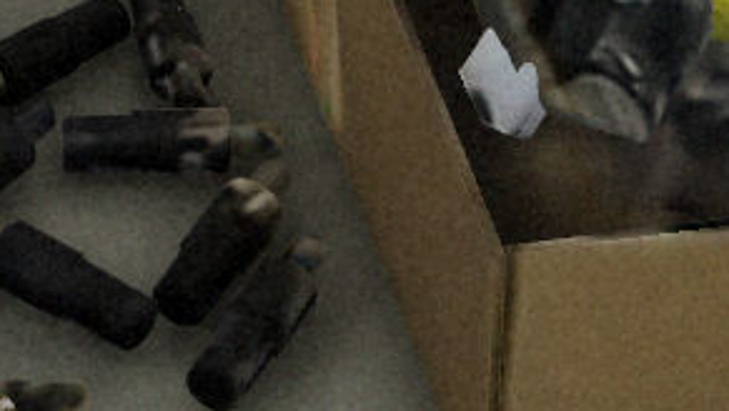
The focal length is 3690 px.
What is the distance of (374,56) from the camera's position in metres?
0.916

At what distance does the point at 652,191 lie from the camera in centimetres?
85.8

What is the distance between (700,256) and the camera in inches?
32.74

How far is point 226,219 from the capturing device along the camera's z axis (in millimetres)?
927

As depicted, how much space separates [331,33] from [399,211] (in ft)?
0.230

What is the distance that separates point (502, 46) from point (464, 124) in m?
0.025

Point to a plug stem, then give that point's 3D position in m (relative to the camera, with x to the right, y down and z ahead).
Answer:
(274, 296), at (-0.022, 0.022, 0.907)

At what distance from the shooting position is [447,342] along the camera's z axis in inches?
34.73

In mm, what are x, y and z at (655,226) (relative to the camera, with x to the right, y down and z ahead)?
(67, 5, 855)

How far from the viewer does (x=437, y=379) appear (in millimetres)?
901

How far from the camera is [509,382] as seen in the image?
2.765 ft

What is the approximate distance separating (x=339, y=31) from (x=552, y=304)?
15.3 centimetres

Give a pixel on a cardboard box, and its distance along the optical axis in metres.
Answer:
[552, 332], 0.835 metres

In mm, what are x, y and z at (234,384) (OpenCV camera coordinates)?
(-31, 43, 888)

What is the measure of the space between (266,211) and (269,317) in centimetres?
4.1

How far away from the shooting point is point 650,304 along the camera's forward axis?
0.838m
